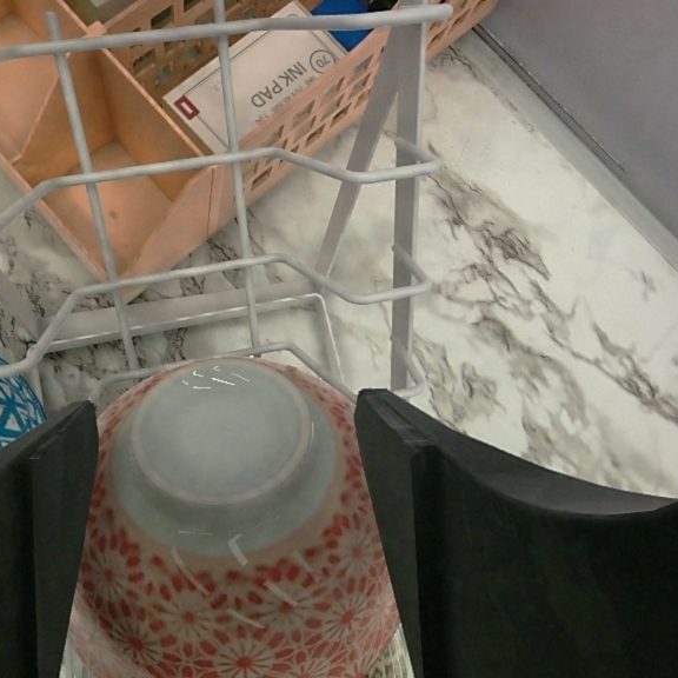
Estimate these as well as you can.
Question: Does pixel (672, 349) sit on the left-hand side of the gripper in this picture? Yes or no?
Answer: no

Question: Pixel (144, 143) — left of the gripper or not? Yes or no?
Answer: yes

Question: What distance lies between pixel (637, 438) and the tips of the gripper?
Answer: 31.6 cm

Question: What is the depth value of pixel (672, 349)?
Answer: 36.3 cm

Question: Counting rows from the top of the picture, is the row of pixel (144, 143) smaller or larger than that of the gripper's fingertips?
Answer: smaller

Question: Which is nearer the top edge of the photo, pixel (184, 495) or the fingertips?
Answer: the fingertips

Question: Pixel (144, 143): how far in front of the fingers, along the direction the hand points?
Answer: 19.1 cm

